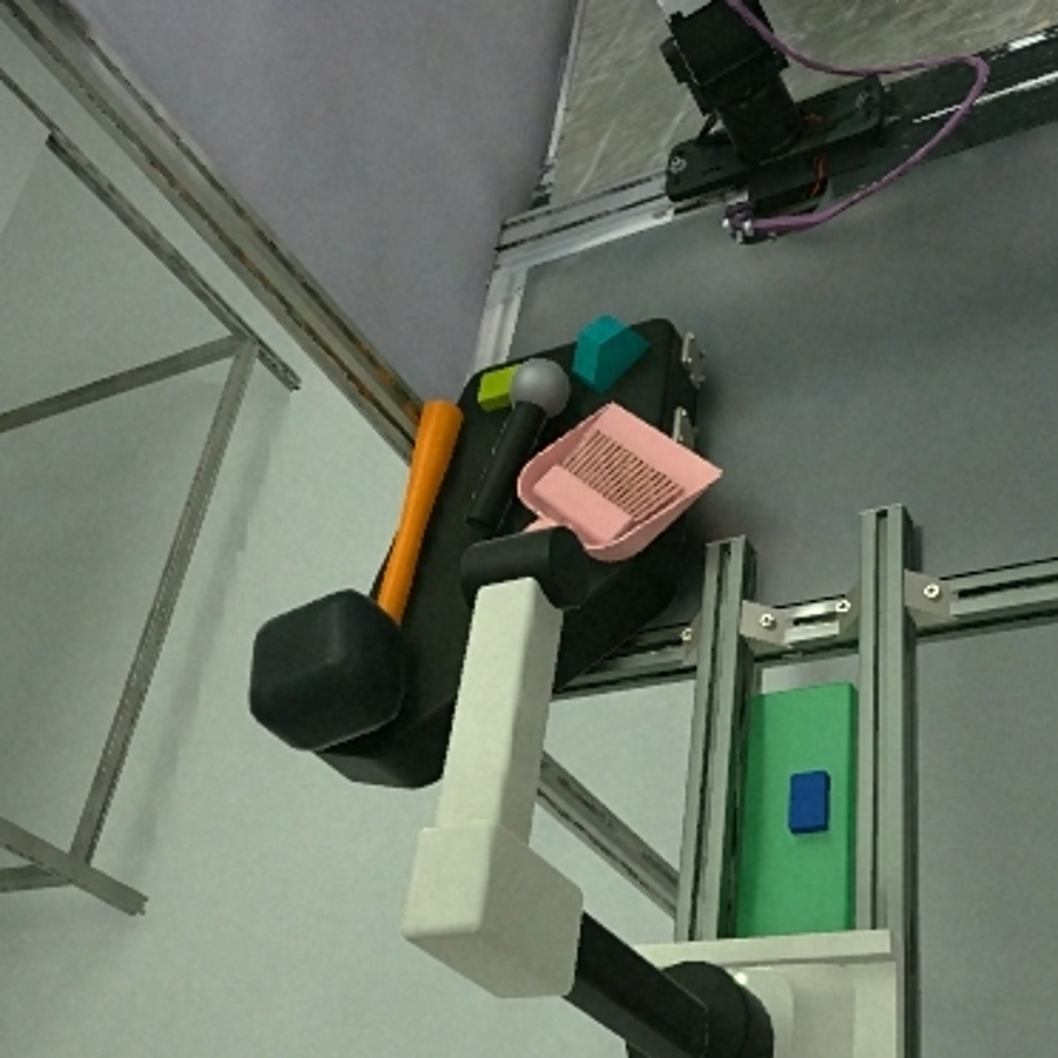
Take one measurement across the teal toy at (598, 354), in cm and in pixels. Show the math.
Real size ≈ 5.5 cm
Edges: (577, 376), (626, 327)
Size in the image = √((626 - 577)² + (376 - 327)²) = 69 px
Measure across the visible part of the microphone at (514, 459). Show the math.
Real size ≈ 14.3 cm
Edges: (490, 534), (548, 361)
Size in the image = √((548 - 490)² + (534 - 361)²) = 182 px
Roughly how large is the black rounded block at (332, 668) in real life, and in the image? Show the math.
Real size ≈ 11.7 cm
Edges: (247, 701), (403, 642)
Size in the image = √((403 - 247)² + (701 - 642)²) = 167 px
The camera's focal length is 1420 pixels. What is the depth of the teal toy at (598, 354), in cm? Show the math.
Depth = focal length · real size / size in the image = 1420 · 5.5 / 69 = 113.2 cm
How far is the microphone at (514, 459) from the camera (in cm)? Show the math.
Depth = focal length · real size / size in the image = 1420 · 14.3 / 182 = 111.6 cm
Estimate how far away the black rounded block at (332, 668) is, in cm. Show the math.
Depth = focal length · real size / size in the image = 1420 · 11.7 / 167 = 99.5 cm
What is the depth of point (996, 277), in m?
1.061
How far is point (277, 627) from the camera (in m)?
1.025
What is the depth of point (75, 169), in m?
2.464
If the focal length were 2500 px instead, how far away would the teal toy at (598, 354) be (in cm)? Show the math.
Depth = focal length · real size / size in the image = 2500 · 5.5 / 69 = 199.3 cm
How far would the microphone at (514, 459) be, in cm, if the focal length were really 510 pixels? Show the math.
Depth = focal length · real size / size in the image = 510 · 14.3 / 182 = 40.1 cm
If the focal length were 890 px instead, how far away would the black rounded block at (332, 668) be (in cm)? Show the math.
Depth = focal length · real size / size in the image = 890 · 11.7 / 167 = 62.4 cm
